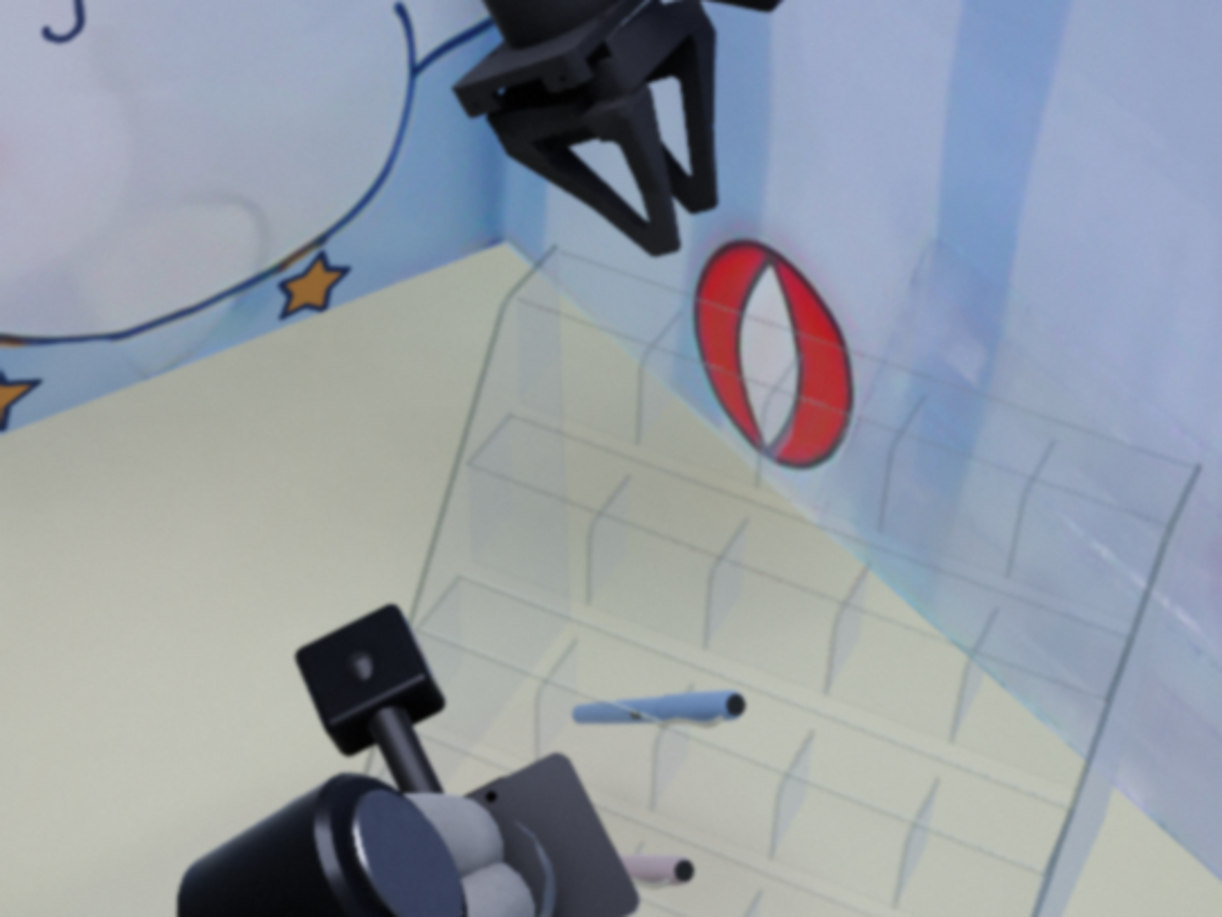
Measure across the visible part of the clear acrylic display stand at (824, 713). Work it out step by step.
Actual size: about 33.5 cm
Edge pixels: (420, 577), (1107, 809)
Apparent size = sqrt((1107 - 420)^2 + (809 - 577)^2) = 725 px
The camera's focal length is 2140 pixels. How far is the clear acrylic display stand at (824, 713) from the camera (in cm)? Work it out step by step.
Distance from the camera = focal length * actual size / apparent size = 2140 * 33.5 / 725 = 98.9 cm
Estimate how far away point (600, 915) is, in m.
0.769
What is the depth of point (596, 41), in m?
0.813
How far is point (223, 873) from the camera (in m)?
0.591
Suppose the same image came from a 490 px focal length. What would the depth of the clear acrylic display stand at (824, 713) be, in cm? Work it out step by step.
Distance from the camera = focal length * actual size / apparent size = 490 * 33.5 / 725 = 22.6 cm
